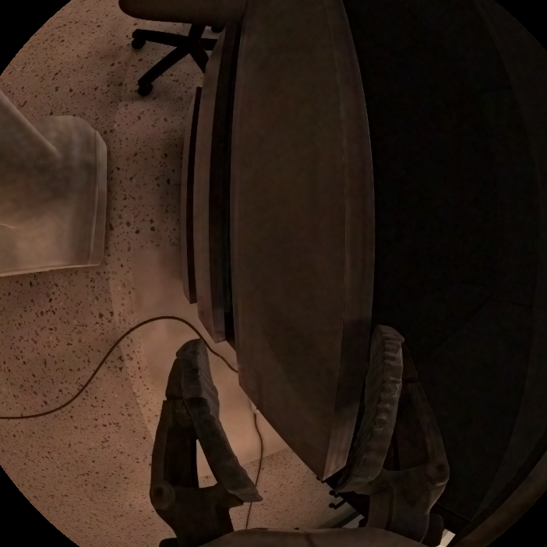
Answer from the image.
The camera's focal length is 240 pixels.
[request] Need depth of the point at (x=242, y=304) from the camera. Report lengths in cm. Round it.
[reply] 20 centimeters
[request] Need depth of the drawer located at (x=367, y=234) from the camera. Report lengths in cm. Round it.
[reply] 10 centimeters
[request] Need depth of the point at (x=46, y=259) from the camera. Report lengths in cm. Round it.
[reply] 33 centimeters
